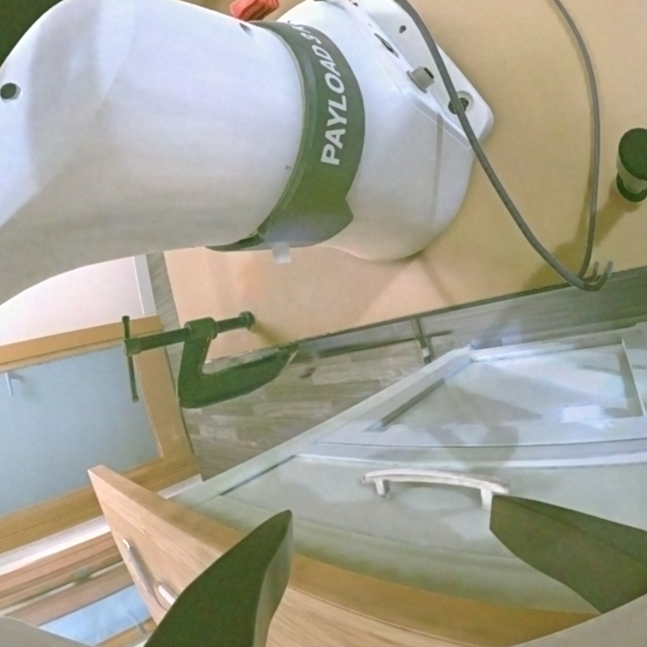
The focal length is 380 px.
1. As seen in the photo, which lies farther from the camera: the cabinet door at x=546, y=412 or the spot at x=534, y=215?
the cabinet door at x=546, y=412
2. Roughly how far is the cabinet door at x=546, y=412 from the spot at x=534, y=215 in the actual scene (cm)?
32.1 centimetres
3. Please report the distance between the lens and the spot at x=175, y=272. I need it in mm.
482 millimetres
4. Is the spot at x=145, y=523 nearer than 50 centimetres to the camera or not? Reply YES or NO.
YES
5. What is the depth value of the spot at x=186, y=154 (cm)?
10.2 centimetres
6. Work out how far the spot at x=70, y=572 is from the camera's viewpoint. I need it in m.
1.192 metres
